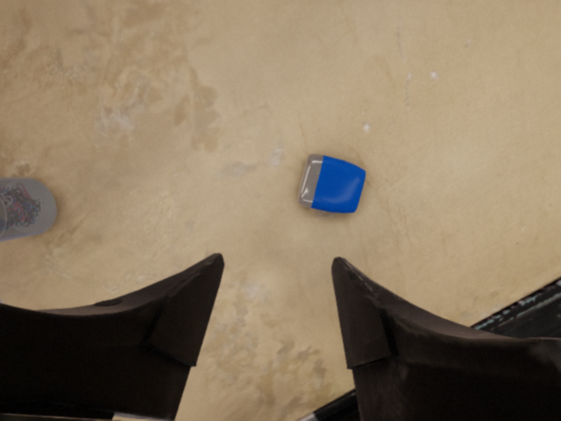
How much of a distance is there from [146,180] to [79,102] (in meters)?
0.092

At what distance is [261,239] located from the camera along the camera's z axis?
228 millimetres

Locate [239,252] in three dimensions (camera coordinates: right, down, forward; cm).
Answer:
(-4.0, 4.1, 23.0)

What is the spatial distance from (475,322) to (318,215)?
194mm

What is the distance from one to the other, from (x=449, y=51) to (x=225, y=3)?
198mm

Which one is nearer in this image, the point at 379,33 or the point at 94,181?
the point at 379,33

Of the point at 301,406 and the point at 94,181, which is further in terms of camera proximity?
the point at 301,406

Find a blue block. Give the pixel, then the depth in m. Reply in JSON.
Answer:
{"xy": [336, 195], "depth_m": 0.198}

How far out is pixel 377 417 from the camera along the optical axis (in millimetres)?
82

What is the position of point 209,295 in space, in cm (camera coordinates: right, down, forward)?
(-3.8, 4.5, 12.4)

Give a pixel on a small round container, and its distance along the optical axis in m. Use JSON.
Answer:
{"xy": [36, 208], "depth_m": 0.209}

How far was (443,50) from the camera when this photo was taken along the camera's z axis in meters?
0.202

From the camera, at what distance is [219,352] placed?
0.805ft

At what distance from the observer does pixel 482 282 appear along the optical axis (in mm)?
229

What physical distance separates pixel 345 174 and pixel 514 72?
0.574 ft

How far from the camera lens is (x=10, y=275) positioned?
0.239 meters

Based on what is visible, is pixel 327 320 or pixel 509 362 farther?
pixel 327 320

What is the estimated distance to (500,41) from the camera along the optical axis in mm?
200

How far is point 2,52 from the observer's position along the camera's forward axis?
210mm
